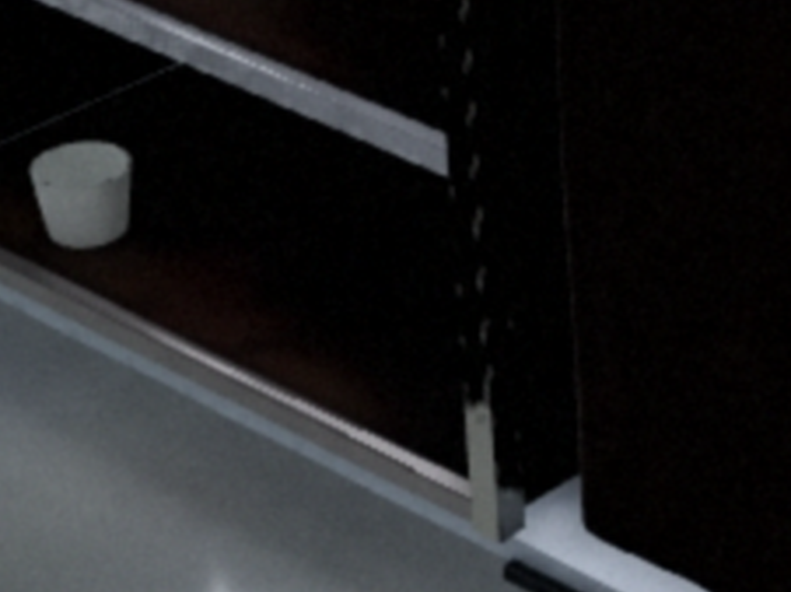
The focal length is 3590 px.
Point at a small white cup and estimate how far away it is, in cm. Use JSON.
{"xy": [89, 173], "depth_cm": 300.0}
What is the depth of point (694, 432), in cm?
249.2
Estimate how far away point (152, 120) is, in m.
3.157
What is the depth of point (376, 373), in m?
2.781
